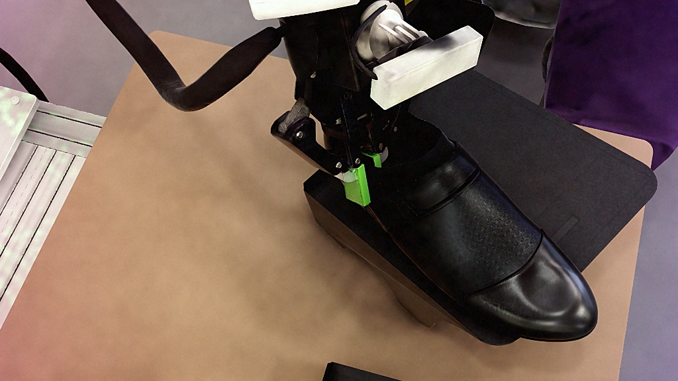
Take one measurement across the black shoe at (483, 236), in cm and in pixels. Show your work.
True size ≈ 9.0 cm
Opposite edges: (434, 284), (516, 205)
Size in the image = sqrt((516 - 434)^2 + (284 - 205)^2) = 114 px
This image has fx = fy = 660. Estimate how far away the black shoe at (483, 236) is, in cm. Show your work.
Depth = focal length * true size / size in the image = 660 * 9.0 / 114 = 52.1 cm
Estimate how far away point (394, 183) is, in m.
0.511
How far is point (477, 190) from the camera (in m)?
0.501
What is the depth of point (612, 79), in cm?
82.6
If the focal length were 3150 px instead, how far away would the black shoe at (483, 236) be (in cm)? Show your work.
Depth = focal length * true size / size in the image = 3150 * 9.0 / 114 = 248.7 cm
